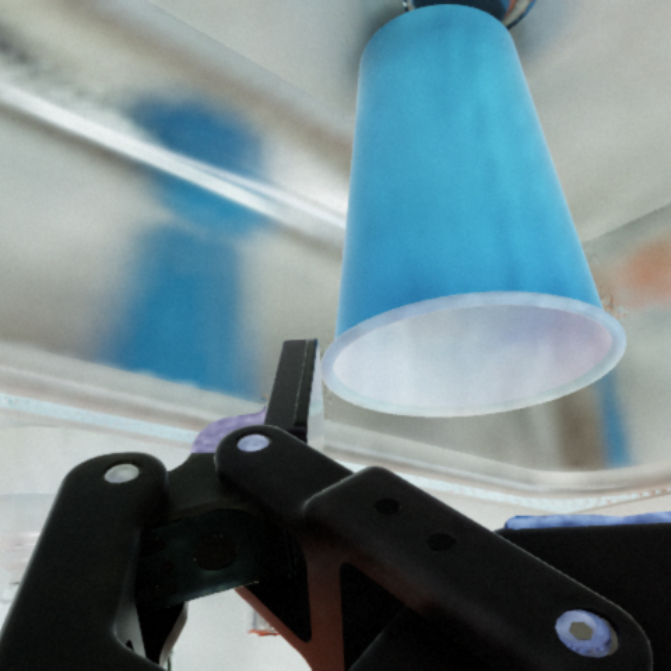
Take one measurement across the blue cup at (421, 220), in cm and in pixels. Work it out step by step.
True size ≈ 12.8 cm
Endpoints: (360, 60), (495, 412)
Size in the image = √((495 − 360)² + (412 − 60)²) = 377 px
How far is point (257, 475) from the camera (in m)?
0.106
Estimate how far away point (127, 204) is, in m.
0.271
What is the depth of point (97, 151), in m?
0.266
